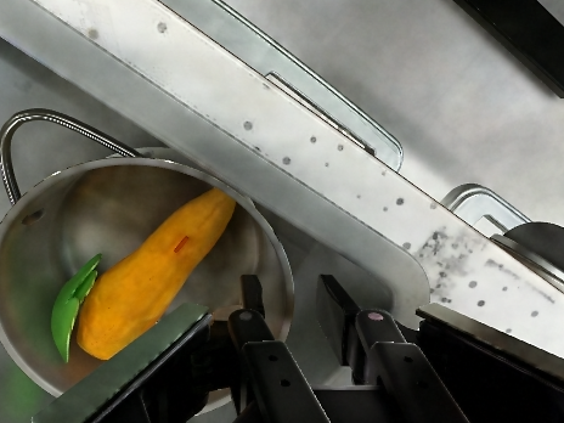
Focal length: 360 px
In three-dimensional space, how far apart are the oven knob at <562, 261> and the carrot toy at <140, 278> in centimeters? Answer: 22.0
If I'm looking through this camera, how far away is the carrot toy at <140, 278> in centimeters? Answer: 16.6
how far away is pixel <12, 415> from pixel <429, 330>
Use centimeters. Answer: 18.7
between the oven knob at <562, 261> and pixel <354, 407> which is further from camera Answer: oven knob at <562, 261>
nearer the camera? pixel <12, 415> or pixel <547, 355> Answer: pixel <547, 355>
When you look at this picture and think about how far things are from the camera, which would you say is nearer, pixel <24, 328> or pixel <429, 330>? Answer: pixel <429, 330>
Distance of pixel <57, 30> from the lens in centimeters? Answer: 10.0
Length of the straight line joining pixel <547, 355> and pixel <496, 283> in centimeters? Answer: 6.1
